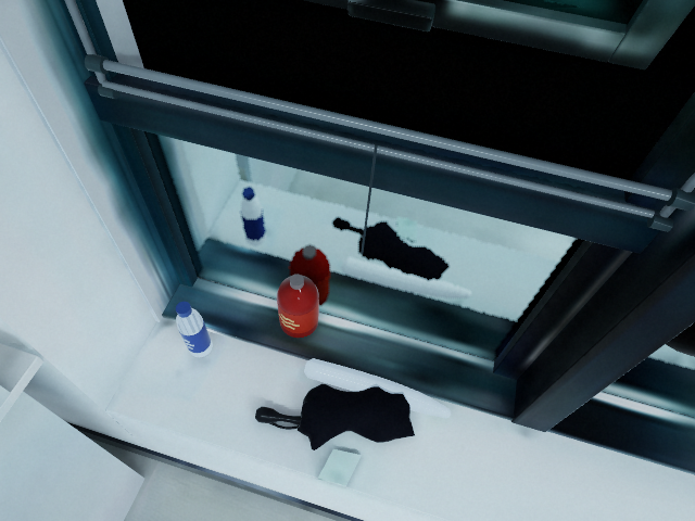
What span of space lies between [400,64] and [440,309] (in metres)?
0.86

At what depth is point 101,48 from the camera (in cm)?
74.9

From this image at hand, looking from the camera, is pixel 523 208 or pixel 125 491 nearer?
pixel 523 208

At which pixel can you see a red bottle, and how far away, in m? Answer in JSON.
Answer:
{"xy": [293, 309], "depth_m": 1.121}

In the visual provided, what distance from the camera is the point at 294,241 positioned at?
1.06 metres

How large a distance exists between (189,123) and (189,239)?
44.8 centimetres

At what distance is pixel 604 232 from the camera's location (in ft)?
2.37

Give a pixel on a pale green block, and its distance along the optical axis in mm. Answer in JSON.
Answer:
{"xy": [342, 473], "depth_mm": 1060}

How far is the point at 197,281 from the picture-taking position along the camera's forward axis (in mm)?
1317

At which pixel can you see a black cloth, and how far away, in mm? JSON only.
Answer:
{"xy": [369, 419], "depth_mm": 1085}

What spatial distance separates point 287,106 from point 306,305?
0.56 metres

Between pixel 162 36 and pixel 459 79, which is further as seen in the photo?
pixel 162 36

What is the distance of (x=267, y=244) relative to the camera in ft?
3.61

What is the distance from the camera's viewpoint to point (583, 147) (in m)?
1.59

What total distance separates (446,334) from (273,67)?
1119 millimetres

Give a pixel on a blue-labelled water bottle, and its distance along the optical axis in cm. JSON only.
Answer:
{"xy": [203, 343], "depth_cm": 116.1}

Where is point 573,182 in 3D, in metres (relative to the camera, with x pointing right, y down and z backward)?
(0.329, -0.113, -0.708)

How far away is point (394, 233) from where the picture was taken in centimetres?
94.5

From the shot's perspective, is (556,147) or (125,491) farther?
(556,147)

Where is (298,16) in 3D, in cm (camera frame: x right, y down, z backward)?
(-15.5, -76.4, -152.8)

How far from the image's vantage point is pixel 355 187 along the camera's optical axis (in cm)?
87.3
